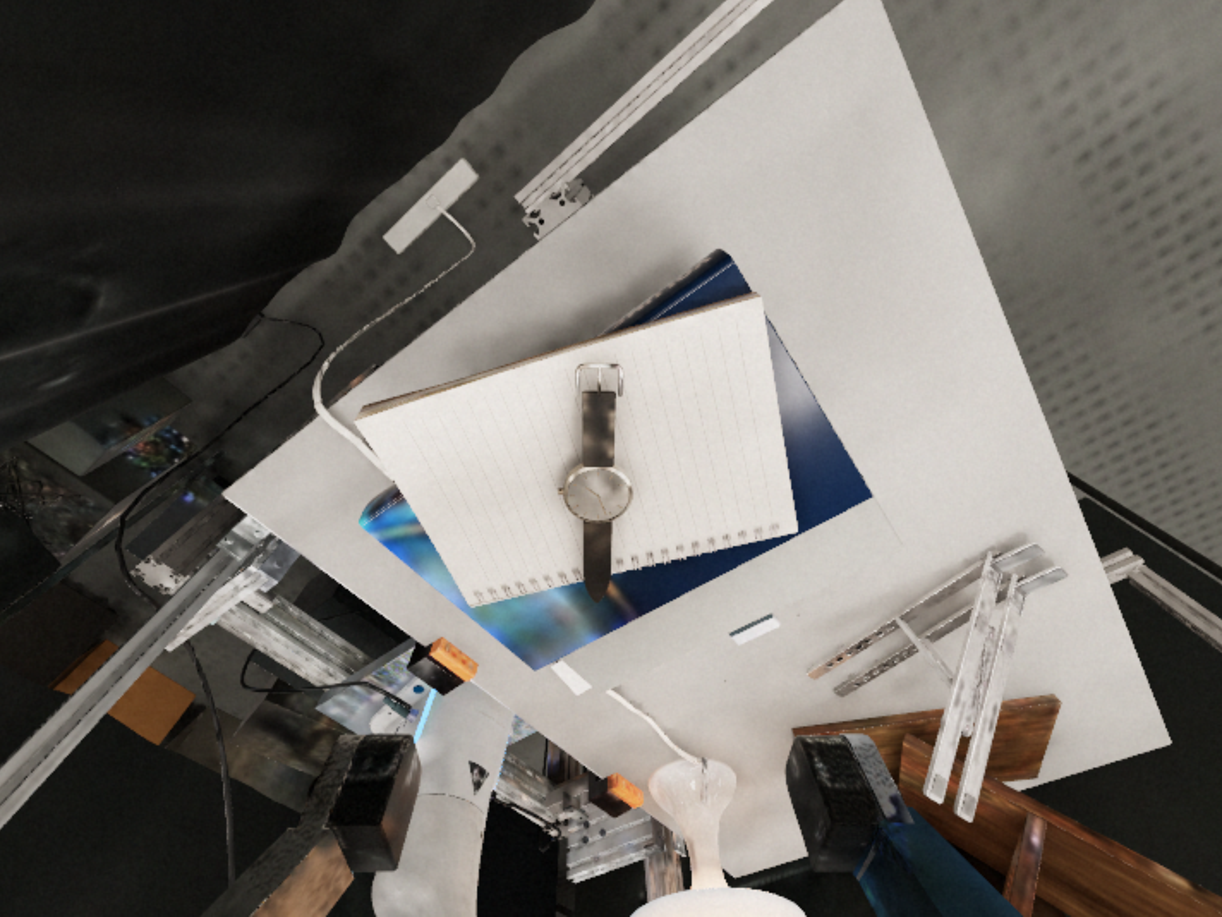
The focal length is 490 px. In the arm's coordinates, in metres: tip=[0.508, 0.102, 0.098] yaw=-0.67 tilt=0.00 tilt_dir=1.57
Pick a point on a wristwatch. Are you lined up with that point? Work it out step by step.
Wristwatch: pixel (591, 495)
Where the gripper would land: (597, 440)
Error right in the picture ≈ -0.003 m
Error up in the picture ≈ -0.032 m
Picture right, in the arm's axes = (cos(yaw), sin(yaw)) = (cos(-0.67), sin(-0.67)) = (0.784, -0.621)
Picture up, in the arm's axes = (-sin(yaw), cos(yaw)) = (0.621, 0.784)
Move = error right × picture right + error up × picture up = -0.003 × (0.784, -0.621) + (-0.032) × (0.621, 0.784) = (-0.022, -0.023) m
New position = tip + move = (0.508, 0.102) + (-0.022, -0.023) = (0.486, 0.079) m
Distance to move = √((-0.022)² + (-0.023)²) = 0.032 m
Lined up (within 0.02 m)? 0.032 ≥ 0.02, so no
